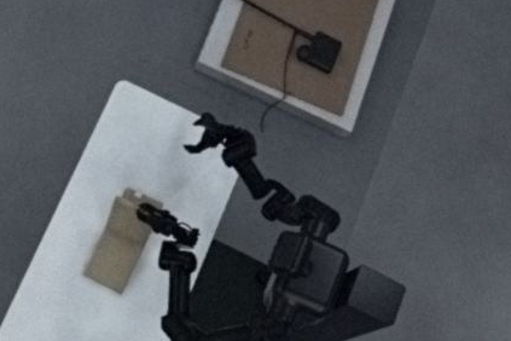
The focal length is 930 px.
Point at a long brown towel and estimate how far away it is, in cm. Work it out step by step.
Position in the image: (118, 241)
Edges: (101, 285), (142, 194)
Span in pixels = sqrt((142 - 101)^2 + (285 - 194)^2) = 100 px
True span: about 39.3 cm
Depth = focal length * true span / span in pixels = 930 * 39.3 / 100 = 365.5 cm
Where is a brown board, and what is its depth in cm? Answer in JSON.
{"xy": [253, 52], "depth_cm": 470.8}
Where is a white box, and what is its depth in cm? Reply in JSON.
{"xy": [230, 11], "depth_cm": 474.5}
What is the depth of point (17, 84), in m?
4.472
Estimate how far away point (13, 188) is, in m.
4.341
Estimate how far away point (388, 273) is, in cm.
470.0
